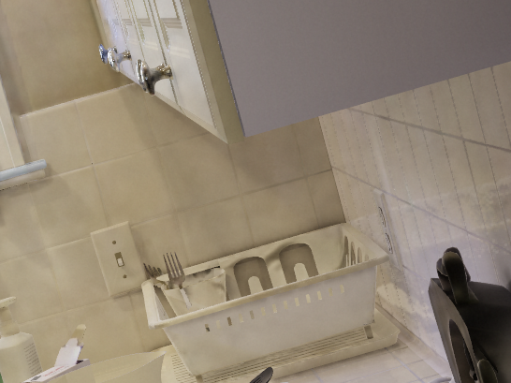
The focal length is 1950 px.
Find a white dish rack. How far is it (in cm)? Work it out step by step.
Location: (300, 309)
Endpoints: (165, 334), (376, 275)
Apparent span = √((376 − 165)² + (334 − 275)²) = 219 px
Actual span ≈ 31.7 cm
Distance = focal length × actual span / apparent span = 1950 × 31.7 / 219 = 282.3 cm
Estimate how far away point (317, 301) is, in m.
2.86
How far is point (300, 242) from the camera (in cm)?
323.4
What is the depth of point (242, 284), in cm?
327.3
